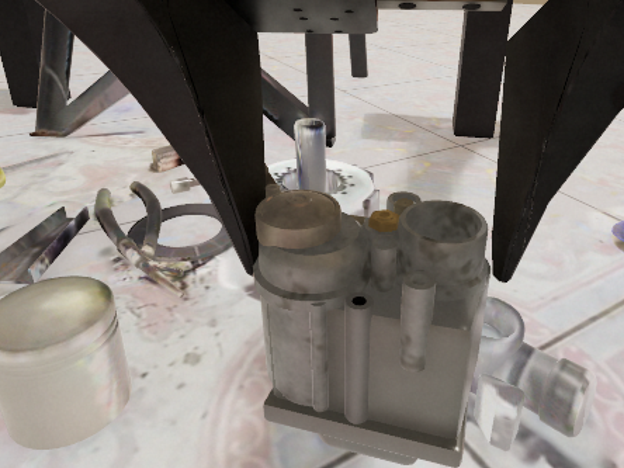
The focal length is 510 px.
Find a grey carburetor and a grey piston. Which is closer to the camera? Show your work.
Grey carburetor: pixel (375, 364), depth ≈ 15.1 cm
Grey piston: pixel (58, 404), depth ≈ 23.8 cm
Compare the depths: 15.1 < 23.8
Closer: grey carburetor
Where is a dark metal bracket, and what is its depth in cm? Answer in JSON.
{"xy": [31, 255], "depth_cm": 39.0}
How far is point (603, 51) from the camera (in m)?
0.099
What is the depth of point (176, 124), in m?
0.120
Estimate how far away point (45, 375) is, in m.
0.231
